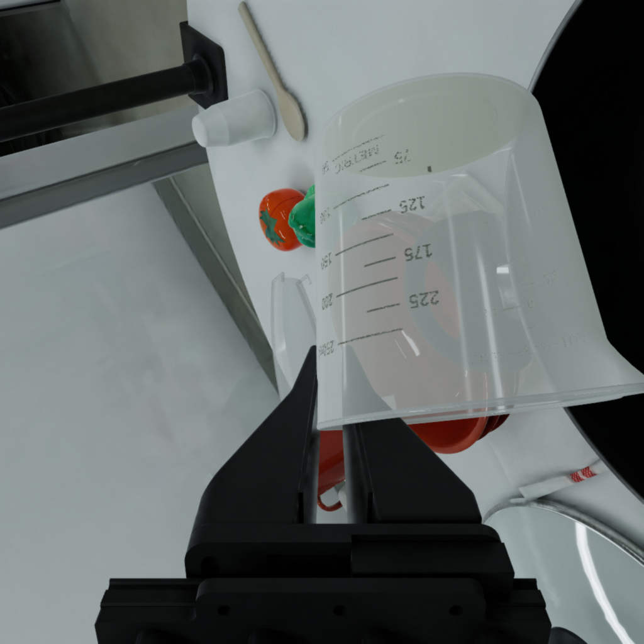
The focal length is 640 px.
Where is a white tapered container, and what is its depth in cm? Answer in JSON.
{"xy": [240, 120], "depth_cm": 57.8}
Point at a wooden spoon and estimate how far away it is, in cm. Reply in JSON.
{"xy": [287, 109], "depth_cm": 56.9}
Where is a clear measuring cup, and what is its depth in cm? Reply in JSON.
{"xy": [453, 271], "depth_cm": 14.8}
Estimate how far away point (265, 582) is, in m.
0.111
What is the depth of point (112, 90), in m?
0.613
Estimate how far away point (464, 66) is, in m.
0.391
